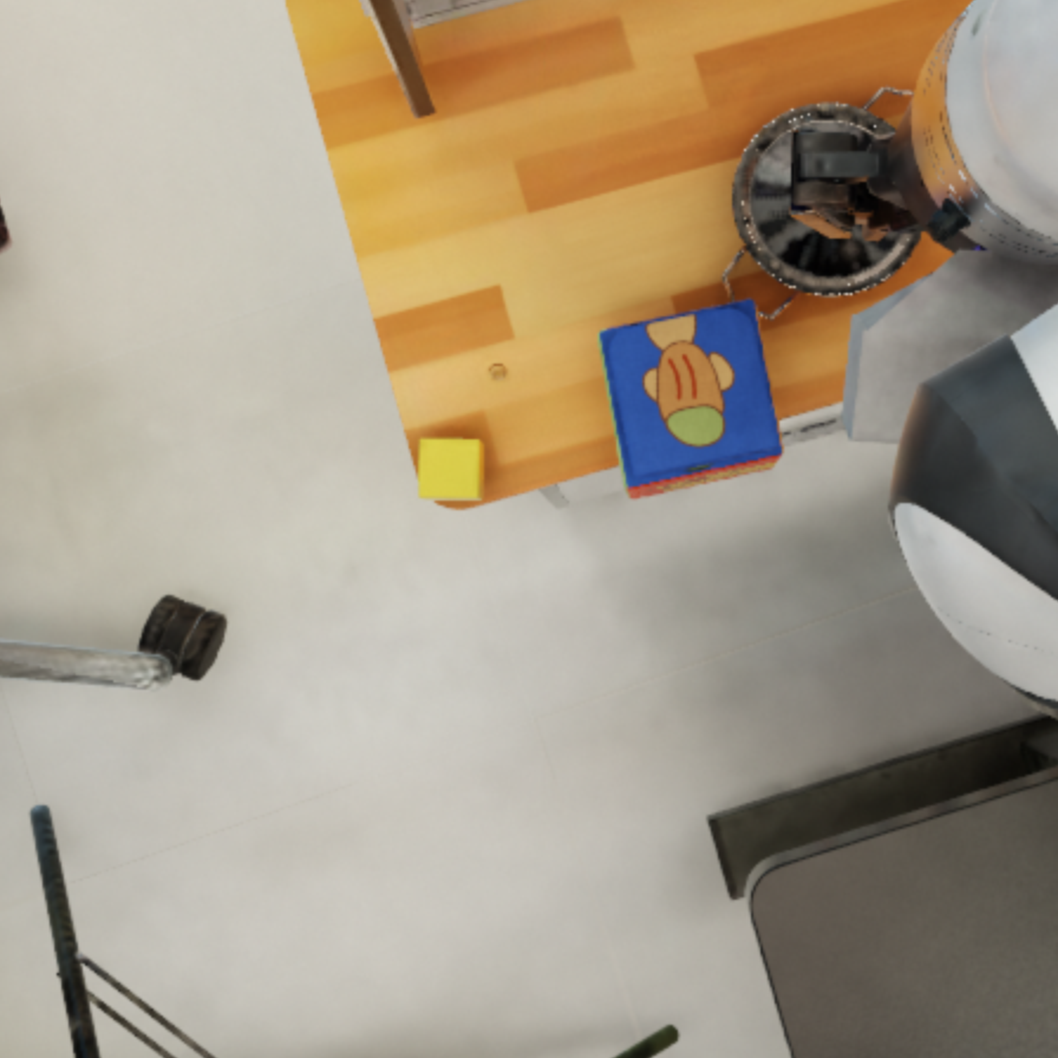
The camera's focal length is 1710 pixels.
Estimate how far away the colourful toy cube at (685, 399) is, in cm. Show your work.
True size ≈ 7.7 cm
Edges: (611, 414), (772, 382)
Size in pixels = sqrt((772 - 611)^2 + (414 - 382)^2) = 164 px
Distance = focal length * true size / size in pixels = 1710 * 7.7 / 164 = 80.3 cm
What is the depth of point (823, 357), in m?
0.887
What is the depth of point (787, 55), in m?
0.899
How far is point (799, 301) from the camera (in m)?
0.888
